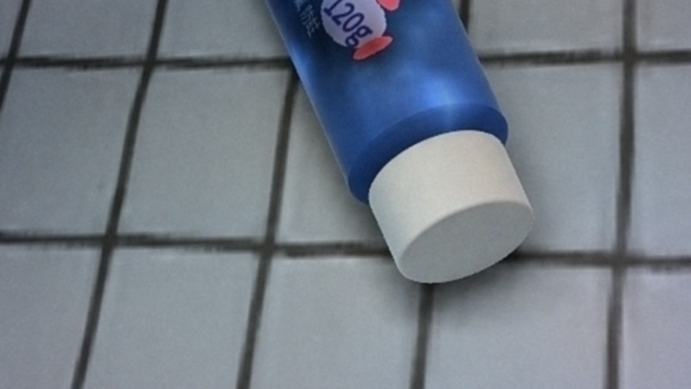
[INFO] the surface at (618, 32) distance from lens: 263 mm
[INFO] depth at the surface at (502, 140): 245 mm
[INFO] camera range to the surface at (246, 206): 271 mm
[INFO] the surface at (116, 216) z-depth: 279 mm
